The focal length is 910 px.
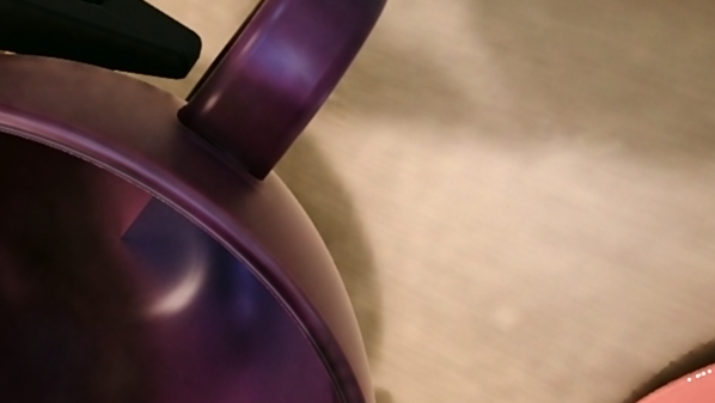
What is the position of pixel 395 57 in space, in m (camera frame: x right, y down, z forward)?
(0.012, -0.046, 0.293)

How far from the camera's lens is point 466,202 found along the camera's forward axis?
0.295 m

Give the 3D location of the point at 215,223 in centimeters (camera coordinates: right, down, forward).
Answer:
(-1.4, 0.2, 9.0)

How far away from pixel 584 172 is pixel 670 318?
5.1cm

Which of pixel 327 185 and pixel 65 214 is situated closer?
pixel 65 214

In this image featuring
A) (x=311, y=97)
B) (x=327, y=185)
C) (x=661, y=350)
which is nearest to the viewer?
(x=311, y=97)

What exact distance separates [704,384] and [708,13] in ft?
0.329

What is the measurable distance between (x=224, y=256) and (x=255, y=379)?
0.074ft

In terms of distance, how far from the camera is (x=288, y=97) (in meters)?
0.101

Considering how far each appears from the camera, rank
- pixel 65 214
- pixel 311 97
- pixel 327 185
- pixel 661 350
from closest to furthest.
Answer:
pixel 311 97
pixel 65 214
pixel 661 350
pixel 327 185

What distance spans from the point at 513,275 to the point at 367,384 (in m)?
0.197

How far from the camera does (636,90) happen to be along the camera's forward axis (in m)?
0.264

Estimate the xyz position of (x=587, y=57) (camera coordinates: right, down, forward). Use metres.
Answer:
(0.066, -0.041, 0.267)

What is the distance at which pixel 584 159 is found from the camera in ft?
0.903

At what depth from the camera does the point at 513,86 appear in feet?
0.914

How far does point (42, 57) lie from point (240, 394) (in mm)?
74

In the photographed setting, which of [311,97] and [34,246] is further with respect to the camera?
[34,246]

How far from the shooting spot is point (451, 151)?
0.293 m

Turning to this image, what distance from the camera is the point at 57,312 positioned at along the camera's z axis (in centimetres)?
17.0

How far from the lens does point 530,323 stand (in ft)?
0.974

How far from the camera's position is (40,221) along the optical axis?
0.538ft

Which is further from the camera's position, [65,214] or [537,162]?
[537,162]

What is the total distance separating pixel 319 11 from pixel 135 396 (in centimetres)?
9.5
